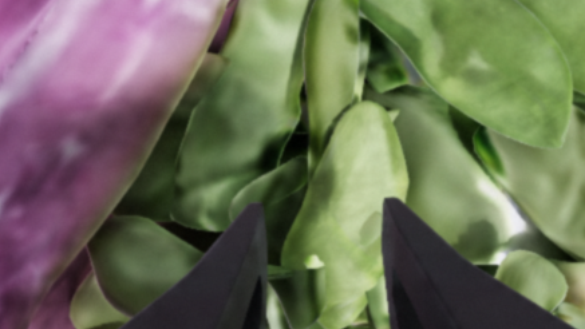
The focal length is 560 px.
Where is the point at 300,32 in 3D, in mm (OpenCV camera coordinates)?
(2, -36, 152)

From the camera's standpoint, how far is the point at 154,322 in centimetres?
7.0

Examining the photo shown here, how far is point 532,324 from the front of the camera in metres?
0.064

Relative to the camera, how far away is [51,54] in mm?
109

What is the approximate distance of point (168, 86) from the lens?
139 millimetres

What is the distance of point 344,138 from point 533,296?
0.193 ft

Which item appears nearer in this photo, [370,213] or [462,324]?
[462,324]

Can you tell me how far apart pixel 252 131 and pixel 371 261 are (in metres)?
0.050

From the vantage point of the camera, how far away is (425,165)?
0.520 ft

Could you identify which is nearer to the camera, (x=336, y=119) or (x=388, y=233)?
(x=388, y=233)

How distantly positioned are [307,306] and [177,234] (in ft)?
0.227

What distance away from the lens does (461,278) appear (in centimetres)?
7.6

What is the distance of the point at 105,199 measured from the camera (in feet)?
0.461

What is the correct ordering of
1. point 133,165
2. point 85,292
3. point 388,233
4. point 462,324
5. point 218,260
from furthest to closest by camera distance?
point 85,292, point 133,165, point 388,233, point 218,260, point 462,324

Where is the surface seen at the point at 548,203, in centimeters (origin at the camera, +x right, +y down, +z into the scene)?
(6.8, 1.0, 14.5)

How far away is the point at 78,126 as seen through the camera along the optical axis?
12.9cm

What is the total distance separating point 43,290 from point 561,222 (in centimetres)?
12.9
